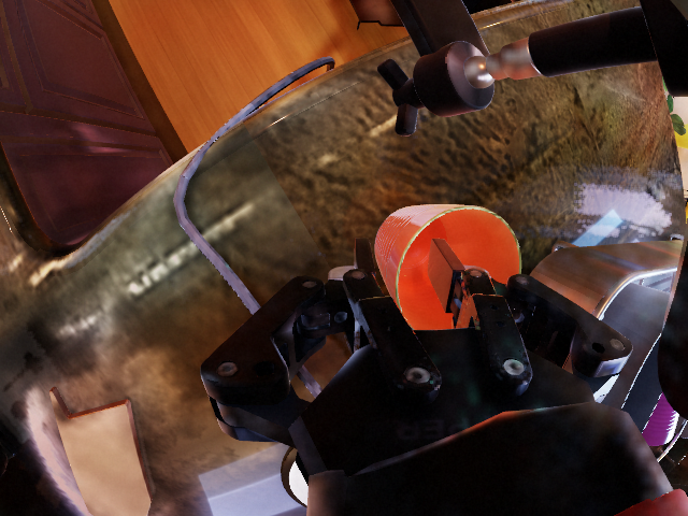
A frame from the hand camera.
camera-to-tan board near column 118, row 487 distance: 26.1 centimetres
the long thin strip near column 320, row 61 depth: 23.6 centimetres
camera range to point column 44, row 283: 20.7 centimetres
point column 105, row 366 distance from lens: 23.4 centimetres
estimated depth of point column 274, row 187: 22.1 centimetres
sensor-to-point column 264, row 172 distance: 21.8 centimetres
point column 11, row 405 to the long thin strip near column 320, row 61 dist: 49.8 centimetres
